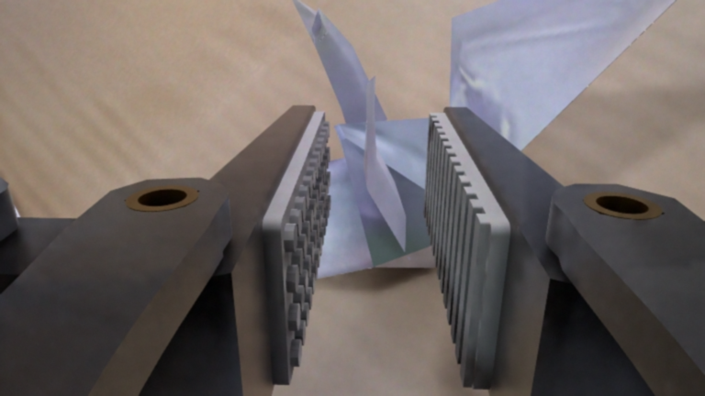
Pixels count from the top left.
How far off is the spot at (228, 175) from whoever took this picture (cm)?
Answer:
6.4
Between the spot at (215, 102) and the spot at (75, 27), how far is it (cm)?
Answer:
9.6
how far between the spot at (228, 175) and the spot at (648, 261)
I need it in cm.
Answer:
4.6
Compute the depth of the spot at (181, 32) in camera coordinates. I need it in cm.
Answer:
22.9
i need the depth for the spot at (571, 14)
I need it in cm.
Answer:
10.9
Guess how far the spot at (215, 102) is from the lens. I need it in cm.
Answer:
21.2
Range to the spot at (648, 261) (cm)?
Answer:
3.5
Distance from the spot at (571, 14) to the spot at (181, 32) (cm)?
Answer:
17.4
